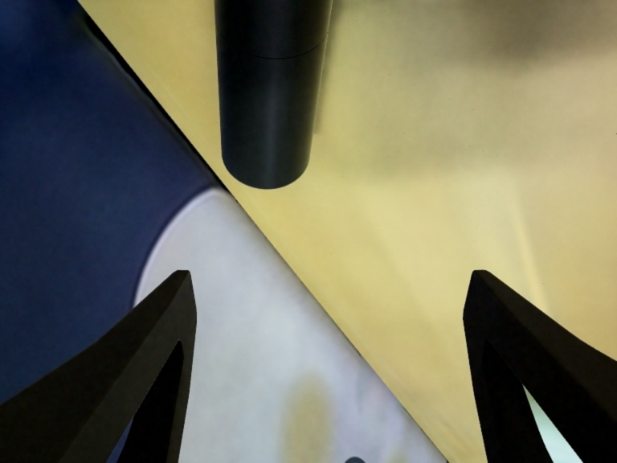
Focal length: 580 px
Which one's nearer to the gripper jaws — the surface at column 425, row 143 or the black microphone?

The black microphone.

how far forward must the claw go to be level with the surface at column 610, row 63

8.9 centimeters.

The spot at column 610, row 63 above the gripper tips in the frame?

Yes.

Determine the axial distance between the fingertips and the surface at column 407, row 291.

14.9 centimeters.

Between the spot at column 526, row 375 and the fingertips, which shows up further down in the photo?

The spot at column 526, row 375.

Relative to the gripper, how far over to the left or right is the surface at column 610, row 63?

Right: 9.1 centimeters.

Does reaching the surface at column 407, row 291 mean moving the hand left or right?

Right.

